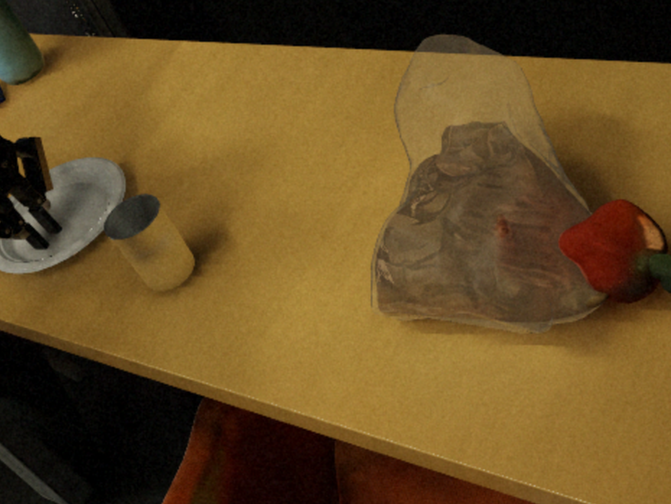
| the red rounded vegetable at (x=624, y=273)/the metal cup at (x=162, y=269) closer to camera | the red rounded vegetable |
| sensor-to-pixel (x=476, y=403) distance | 28 in |
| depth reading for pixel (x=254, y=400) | 31 in |
